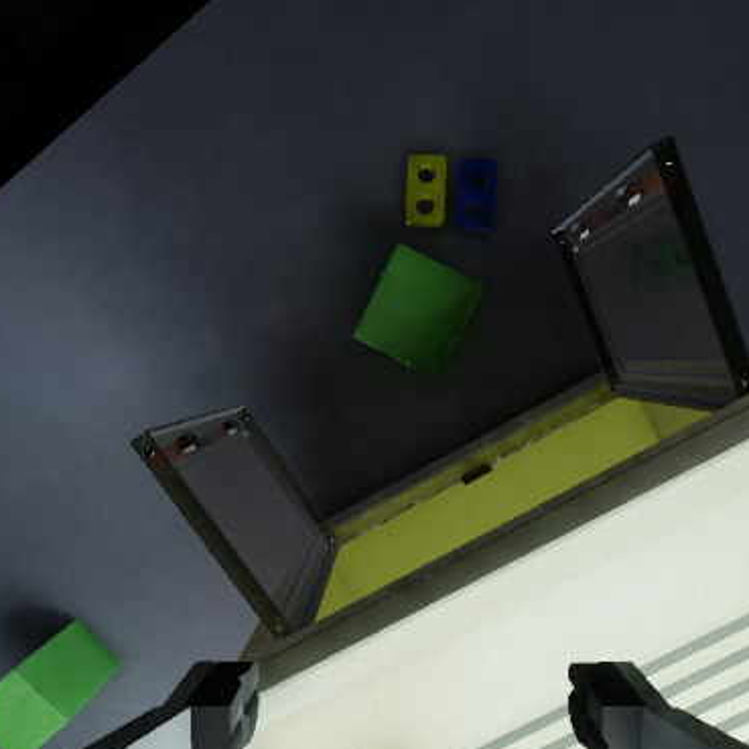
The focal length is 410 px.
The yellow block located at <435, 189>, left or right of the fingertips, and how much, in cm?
right 2.1 centimeters

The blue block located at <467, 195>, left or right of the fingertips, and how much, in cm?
right 4.3 centimeters

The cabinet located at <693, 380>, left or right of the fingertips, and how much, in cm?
right 13.5 centimeters

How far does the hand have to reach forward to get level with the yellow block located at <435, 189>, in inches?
approximately 7.1 inches

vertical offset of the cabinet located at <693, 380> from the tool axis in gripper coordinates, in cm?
up 8.0 centimeters

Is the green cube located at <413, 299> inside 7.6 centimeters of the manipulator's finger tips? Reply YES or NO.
NO

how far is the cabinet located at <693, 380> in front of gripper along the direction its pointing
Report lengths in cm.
approximately 9.3 centimeters

